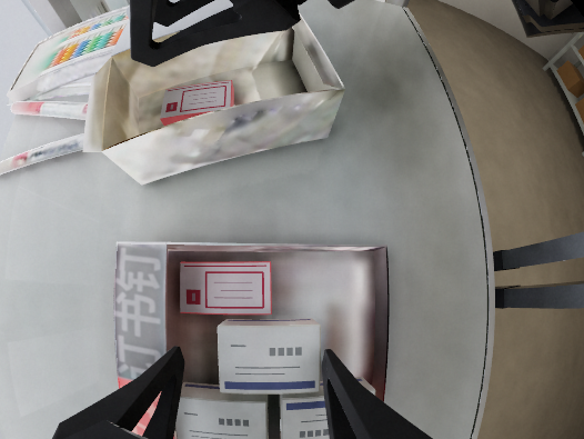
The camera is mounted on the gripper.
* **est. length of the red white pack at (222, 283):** 53 millimeters.
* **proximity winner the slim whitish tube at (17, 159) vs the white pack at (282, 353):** The white pack.
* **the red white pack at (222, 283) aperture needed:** 29 millimeters.
